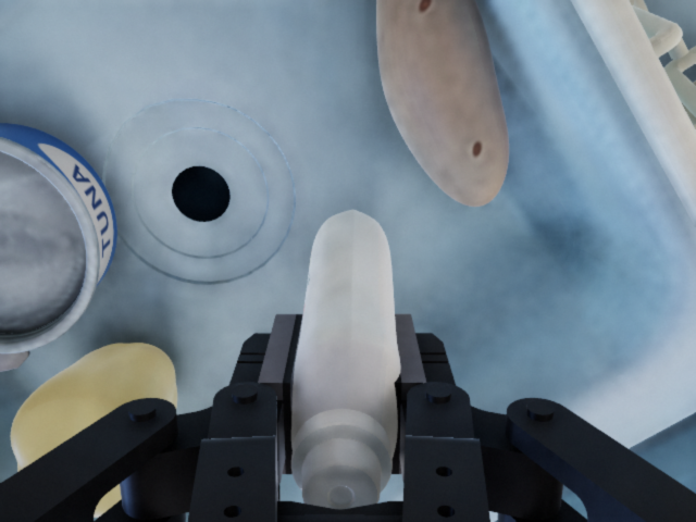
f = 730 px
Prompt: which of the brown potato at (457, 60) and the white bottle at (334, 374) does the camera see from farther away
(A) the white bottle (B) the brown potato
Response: B

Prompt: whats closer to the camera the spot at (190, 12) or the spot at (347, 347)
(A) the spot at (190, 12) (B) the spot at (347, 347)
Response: B

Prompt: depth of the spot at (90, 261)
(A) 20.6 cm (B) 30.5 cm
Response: A

